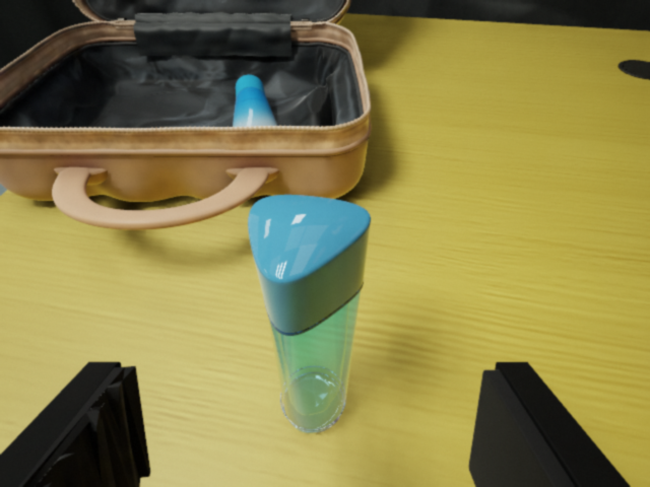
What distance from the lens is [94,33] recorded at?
43.5cm

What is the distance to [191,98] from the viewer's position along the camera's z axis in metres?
0.445

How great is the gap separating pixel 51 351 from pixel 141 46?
339mm

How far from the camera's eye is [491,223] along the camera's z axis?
324 millimetres

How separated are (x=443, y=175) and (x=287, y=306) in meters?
0.282

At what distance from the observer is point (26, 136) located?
0.281 meters

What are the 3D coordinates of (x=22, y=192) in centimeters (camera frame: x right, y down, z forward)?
(-23.7, -4.0, 31.9)

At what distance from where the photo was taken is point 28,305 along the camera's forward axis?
271 mm

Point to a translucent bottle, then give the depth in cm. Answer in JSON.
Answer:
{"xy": [316, 402], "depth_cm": 18.4}

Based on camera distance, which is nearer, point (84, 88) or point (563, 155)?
point (563, 155)

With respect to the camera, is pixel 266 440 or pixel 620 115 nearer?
pixel 266 440

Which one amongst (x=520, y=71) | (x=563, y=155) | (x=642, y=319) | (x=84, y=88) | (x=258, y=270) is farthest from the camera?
(x=520, y=71)

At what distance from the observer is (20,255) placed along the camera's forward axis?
30.2 cm

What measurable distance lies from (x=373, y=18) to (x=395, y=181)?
0.420 metres

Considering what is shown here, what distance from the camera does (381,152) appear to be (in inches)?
15.46

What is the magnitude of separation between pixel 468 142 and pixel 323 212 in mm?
326

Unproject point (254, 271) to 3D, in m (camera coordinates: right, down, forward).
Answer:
(-0.051, 0.020, 0.291)

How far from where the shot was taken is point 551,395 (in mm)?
74
